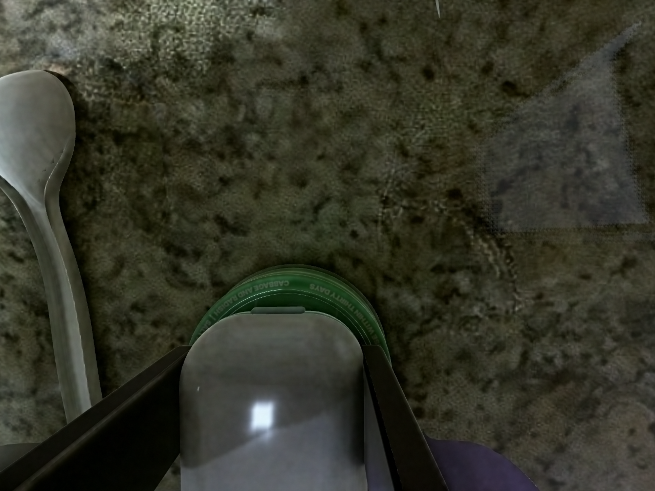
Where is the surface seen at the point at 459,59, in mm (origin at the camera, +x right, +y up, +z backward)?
(53, 75, -85)

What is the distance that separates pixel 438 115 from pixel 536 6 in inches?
2.28

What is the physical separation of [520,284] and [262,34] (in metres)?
0.145

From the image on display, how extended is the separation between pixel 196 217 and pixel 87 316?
58mm

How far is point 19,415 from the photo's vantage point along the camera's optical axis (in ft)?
0.284

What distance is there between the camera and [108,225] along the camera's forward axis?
0.086 metres

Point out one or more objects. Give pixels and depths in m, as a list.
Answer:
- white utensil (51, 119): 0.077 m

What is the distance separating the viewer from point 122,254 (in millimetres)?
86

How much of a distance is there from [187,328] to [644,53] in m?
0.215

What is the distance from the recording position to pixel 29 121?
2.91 inches

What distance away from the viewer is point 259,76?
0.280ft

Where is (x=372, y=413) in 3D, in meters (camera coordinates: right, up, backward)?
(0.008, -0.029, -0.037)

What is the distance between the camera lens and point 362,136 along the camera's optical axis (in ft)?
0.279

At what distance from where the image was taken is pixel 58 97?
8.0 centimetres

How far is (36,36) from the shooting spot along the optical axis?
8.6cm
